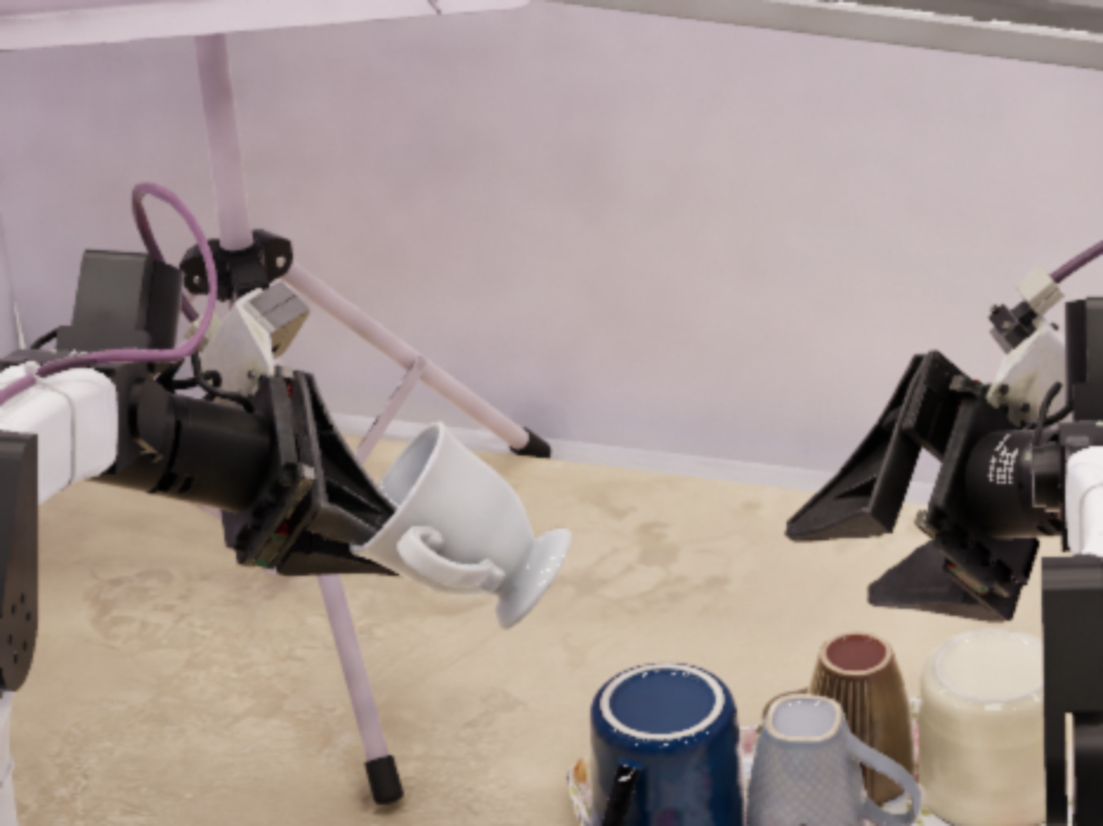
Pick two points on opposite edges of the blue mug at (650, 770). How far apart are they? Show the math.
Real size ≈ 8.7 cm
Opposite edges: (590, 773), (743, 767)
Size in pixels = √((743 − 590)² + (773 − 767)²) = 153 px
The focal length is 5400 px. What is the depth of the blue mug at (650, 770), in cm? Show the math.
Depth = focal length × real size ÷ size in pixels = 5400 × 8.7 ÷ 153 = 307.1 cm
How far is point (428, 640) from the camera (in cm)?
325.5
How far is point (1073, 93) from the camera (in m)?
3.200
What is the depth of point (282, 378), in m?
2.979
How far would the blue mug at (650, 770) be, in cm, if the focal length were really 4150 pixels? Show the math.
Depth = focal length × real size ÷ size in pixels = 4150 × 8.7 ÷ 153 = 236.0 cm
